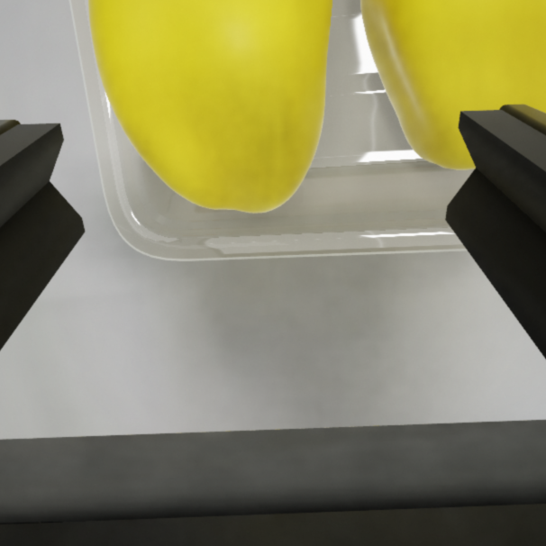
Operator: Tell me the distance from the camera to the spot at pixel [295, 145].
Robot: 0.149 m
Operator: Tell me the distance from the camera to the yellow pepper at [222, 30].
Robot: 0.125 m
Operator: Tell me the distance from the camera to the spot at pixel [299, 183].
Robot: 0.165 m
Operator: Tell me the distance from the camera to the spot at pixel [490, 123].
Robot: 0.085 m
